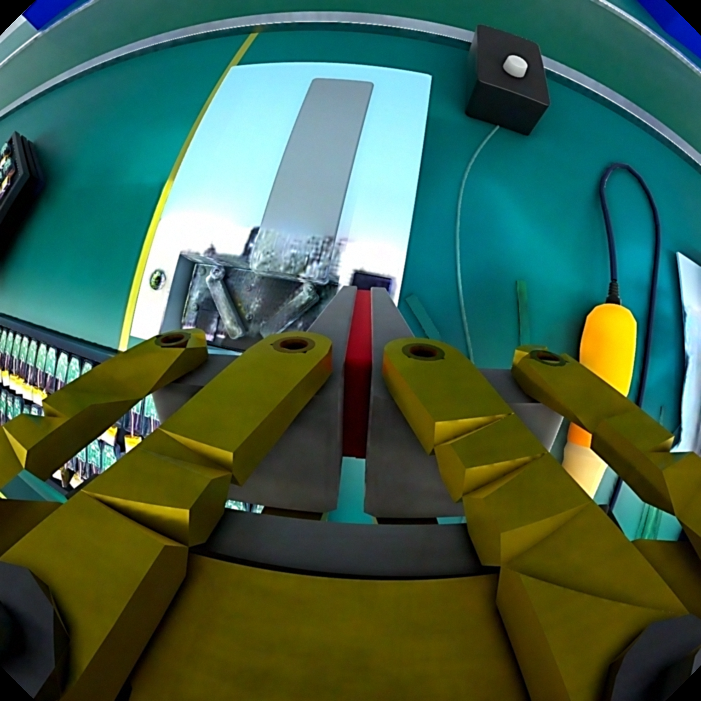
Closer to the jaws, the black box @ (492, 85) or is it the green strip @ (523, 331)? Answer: The green strip sits closer.
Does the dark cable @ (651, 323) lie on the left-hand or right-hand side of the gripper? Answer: Pretty sure it's right.
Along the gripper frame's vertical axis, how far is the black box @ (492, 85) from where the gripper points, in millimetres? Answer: The gripper should go 157 millimeters up.
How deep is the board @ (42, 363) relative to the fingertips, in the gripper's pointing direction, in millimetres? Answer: Estimated 79 millimeters.
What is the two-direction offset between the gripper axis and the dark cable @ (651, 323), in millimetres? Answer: Shift 267 millimeters right and 25 millimeters down.
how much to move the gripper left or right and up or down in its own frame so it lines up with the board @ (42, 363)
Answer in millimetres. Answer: The gripper should go 316 millimeters left and 65 millimeters down.
